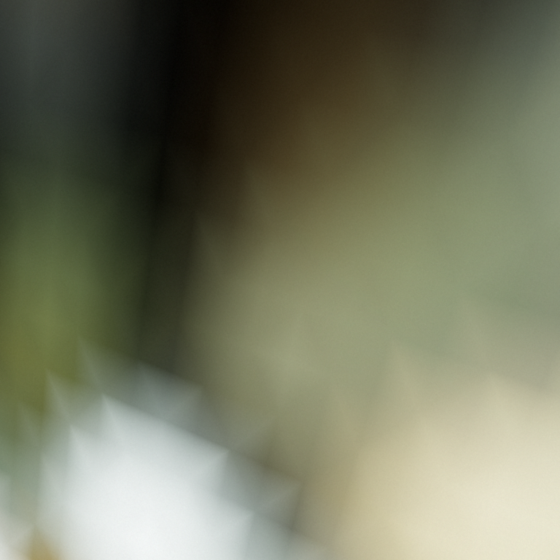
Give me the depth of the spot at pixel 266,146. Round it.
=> 22cm.
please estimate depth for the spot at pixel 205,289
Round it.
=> 25cm.
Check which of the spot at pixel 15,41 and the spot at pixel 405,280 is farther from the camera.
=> The spot at pixel 15,41.
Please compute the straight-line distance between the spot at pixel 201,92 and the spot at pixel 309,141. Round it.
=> 5cm.
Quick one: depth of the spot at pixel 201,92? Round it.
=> 23cm.
